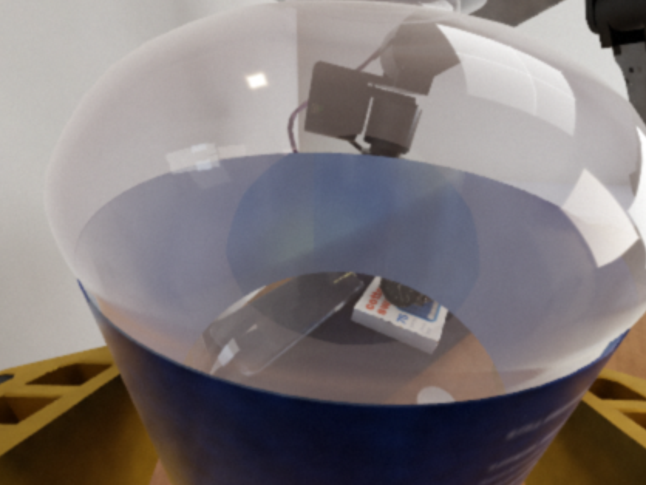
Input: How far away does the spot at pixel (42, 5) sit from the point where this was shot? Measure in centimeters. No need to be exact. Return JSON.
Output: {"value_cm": 13}
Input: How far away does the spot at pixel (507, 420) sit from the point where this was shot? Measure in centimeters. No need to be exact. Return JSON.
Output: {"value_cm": 2}
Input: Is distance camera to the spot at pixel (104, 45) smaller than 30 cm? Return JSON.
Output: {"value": true}
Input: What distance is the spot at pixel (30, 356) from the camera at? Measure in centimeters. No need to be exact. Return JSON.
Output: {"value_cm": 13}
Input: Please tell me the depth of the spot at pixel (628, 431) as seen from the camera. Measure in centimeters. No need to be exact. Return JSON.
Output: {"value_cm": 4}
